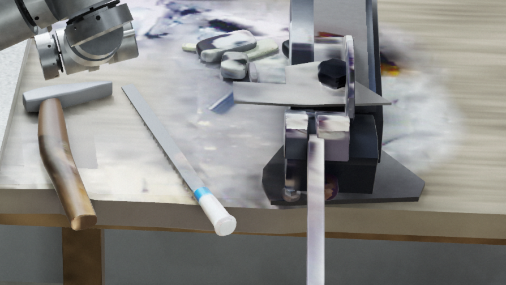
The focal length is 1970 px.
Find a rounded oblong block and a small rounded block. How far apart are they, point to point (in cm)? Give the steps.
Rounded oblong block: at (245, 38), depth ~ 287.9 cm
Small rounded block: at (234, 64), depth ~ 282.2 cm
Gap across the image ~ 4.1 cm
Depth gap = 287.9 - 282.2 = 5.7 cm
Straight-line distance = sqrt(gap across the image**2 + depth gap**2) = sqrt(4.1**2 + 5.7**2) = 7.0 cm
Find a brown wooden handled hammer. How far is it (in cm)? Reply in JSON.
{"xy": [57, 162], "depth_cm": 262.6}
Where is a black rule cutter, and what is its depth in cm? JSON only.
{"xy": [321, 16], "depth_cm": 279.9}
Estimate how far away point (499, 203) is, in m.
2.641
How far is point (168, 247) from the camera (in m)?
3.811
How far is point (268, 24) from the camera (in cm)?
294.5
